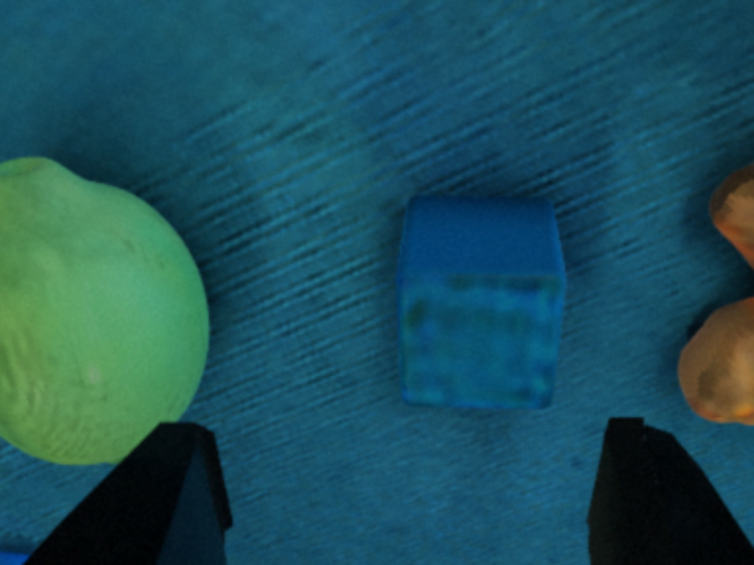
<question>Say the depth of the green lime located at (42,274).</question>
<answer>~120 millimetres</answer>
<question>How wide should I open the fingers to get around the blue block located at (506,341)?</question>
<answer>~28 millimetres</answer>
<question>Please give distance of the green lime located at (42,274) from the blue block located at (506,341).</question>
<answer>~75 millimetres</answer>
